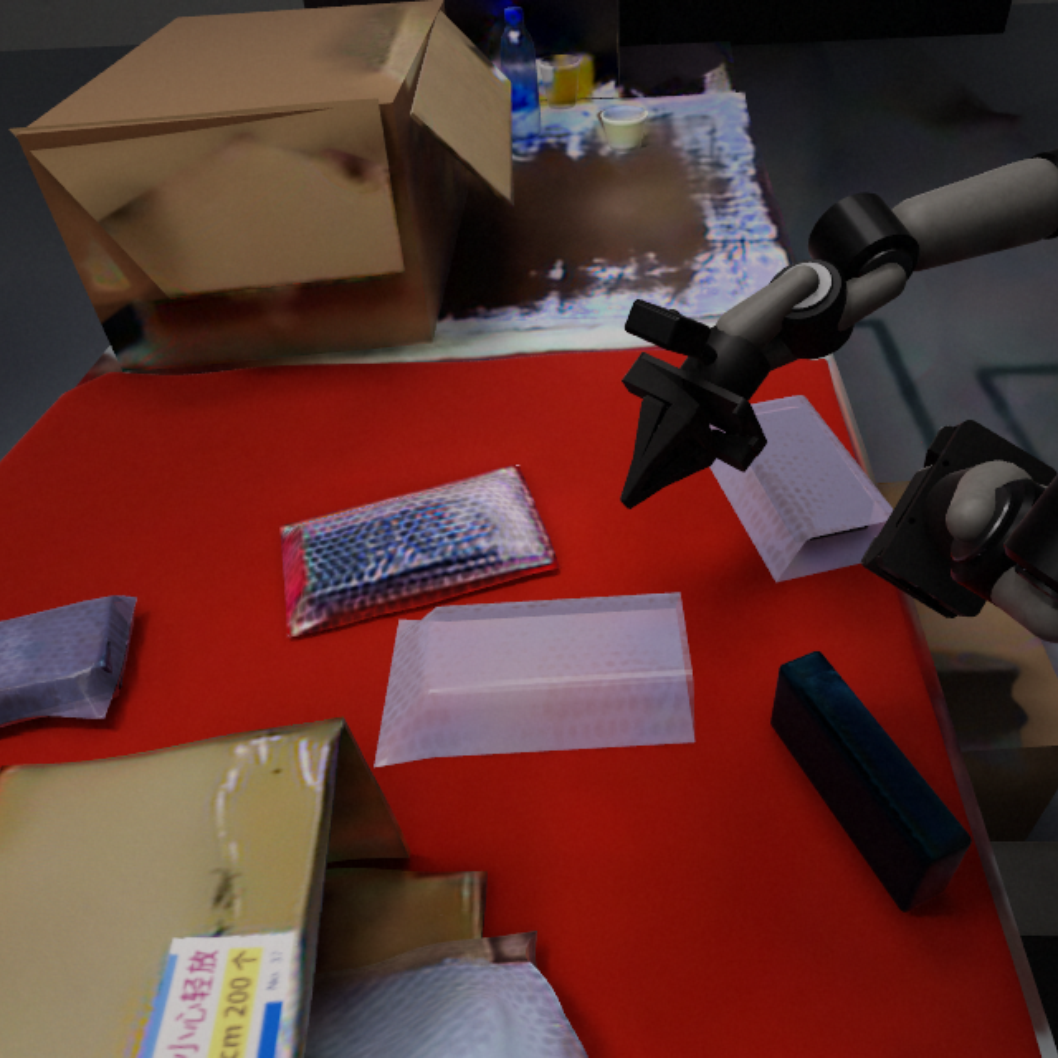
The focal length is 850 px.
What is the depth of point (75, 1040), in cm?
33.9
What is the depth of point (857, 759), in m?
0.528
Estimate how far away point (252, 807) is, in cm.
41.5
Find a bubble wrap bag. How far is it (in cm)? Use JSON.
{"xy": [566, 693], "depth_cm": 61.2}
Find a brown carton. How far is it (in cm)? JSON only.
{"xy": [220, 179], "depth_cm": 88.3}
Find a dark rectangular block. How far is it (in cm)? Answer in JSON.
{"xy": [860, 799], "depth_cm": 53.2}
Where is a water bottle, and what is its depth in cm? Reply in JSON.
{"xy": [513, 55], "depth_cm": 146.9}
